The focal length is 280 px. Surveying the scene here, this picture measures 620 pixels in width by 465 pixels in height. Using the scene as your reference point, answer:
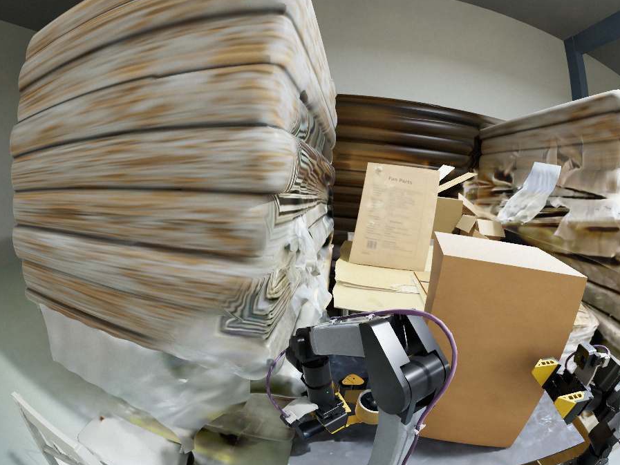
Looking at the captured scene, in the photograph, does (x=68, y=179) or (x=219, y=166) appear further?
(x=68, y=179)

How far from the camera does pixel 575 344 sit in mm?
882

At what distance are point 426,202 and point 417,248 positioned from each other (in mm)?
238

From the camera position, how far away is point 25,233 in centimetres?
70.2

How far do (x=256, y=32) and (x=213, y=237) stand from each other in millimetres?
493

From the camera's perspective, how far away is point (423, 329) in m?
0.34

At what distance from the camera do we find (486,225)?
1.90 m

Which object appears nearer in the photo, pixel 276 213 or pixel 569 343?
pixel 276 213

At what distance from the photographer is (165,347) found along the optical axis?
2.290 feet

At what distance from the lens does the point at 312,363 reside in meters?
0.52

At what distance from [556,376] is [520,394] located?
5.56 inches

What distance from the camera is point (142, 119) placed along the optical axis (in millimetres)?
570

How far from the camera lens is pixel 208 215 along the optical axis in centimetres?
60.6

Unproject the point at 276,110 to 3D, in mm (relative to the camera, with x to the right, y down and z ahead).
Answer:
(-72, -268, 567)

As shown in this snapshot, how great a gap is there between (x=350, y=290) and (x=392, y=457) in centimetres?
83.2

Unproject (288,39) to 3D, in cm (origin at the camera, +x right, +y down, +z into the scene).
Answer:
(-4.8, -44.9, 53.7)

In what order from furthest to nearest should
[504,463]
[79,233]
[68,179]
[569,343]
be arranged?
[569,343] → [79,233] → [68,179] → [504,463]
